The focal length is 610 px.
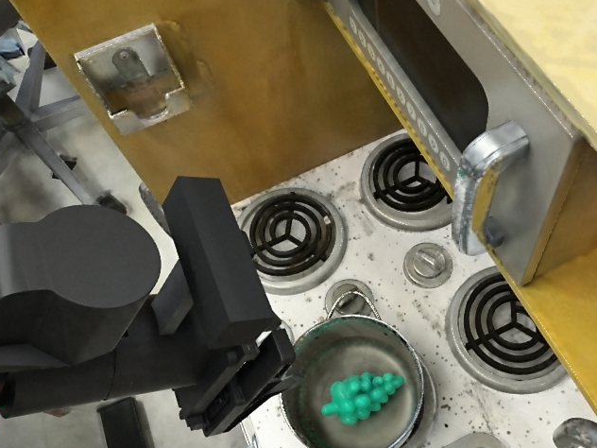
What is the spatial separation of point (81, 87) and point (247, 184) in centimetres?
24.4

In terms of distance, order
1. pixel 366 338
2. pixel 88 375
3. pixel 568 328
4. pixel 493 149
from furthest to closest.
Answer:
pixel 366 338, pixel 568 328, pixel 88 375, pixel 493 149

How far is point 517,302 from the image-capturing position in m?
0.620

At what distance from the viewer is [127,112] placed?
52.3 centimetres

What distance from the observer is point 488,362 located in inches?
23.11

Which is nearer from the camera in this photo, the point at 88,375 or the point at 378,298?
the point at 88,375

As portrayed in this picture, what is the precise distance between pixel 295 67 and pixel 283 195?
0.176 metres

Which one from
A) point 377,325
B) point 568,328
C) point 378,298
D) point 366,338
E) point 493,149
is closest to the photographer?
point 493,149

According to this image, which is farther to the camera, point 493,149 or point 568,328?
point 568,328

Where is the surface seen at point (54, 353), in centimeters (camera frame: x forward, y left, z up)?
(28.7, 11.0, -5.8)

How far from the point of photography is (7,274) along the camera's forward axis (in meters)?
0.255

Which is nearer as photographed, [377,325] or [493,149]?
[493,149]

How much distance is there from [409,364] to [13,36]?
3.176 feet

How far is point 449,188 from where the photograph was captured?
426 millimetres

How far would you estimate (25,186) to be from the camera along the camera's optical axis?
1.559 metres

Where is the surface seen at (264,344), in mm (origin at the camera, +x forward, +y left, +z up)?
(360, 20, -70)

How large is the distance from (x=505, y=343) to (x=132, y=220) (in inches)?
16.73

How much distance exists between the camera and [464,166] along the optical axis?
29.4 centimetres

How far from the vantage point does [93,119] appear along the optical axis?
1628 millimetres

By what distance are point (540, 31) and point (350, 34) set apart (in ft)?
0.885

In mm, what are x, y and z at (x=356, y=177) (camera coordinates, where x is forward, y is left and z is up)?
(733, -71, 57)

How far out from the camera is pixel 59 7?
0.459 metres

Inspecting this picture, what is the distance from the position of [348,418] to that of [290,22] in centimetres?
36.3
